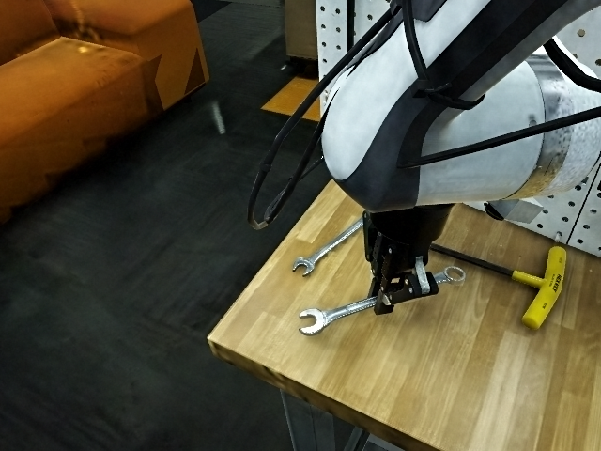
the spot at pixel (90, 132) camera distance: 1.963 m
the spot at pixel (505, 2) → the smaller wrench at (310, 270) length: 0.487 m
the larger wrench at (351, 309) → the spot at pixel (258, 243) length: 1.206 m
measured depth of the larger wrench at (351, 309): 0.554 m
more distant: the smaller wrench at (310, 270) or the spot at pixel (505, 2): the smaller wrench at (310, 270)
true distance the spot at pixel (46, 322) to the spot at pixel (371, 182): 1.587 m
